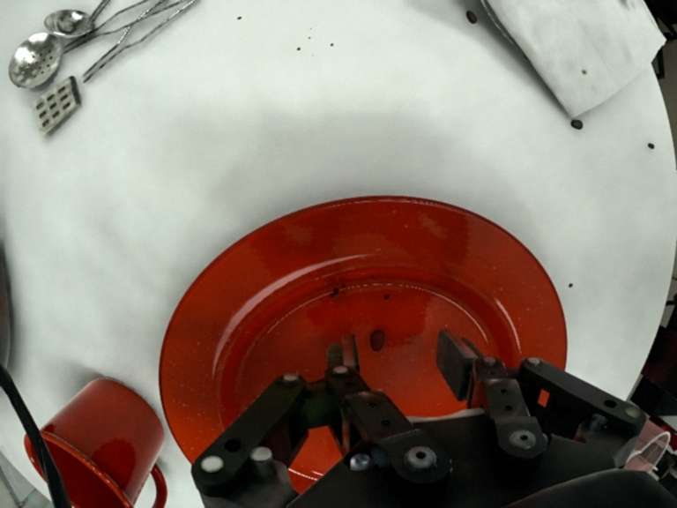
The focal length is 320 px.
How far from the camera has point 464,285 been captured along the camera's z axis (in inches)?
6.32

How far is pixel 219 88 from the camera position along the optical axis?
15.7 cm

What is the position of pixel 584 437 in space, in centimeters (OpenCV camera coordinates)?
(7.4, 5.5, 6.7)

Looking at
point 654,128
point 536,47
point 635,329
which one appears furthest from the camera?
point 635,329

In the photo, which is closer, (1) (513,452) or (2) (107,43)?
(1) (513,452)

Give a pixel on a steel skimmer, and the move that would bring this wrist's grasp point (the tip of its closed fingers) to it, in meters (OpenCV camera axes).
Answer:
[51, 44], offset (-0.239, -0.201, -0.028)

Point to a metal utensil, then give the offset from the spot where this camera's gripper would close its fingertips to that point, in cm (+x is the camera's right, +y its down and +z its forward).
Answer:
(47, 105), offset (-22.9, -15.0, -2.0)

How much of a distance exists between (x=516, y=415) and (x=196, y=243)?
0.174 meters

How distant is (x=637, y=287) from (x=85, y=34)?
0.473 metres

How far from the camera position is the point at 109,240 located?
17.1cm

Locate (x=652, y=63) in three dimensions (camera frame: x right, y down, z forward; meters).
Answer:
(1.472, -0.894, 0.804)

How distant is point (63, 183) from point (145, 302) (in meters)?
0.104

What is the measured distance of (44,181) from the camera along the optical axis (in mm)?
159

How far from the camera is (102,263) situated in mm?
174

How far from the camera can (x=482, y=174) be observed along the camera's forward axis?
0.569 feet

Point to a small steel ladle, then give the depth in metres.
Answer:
(68, 21), 0.126 metres

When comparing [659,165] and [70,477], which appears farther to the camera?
[659,165]

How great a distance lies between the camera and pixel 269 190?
0.171 m

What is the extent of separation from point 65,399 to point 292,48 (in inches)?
13.04

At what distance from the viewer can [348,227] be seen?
0.143 meters
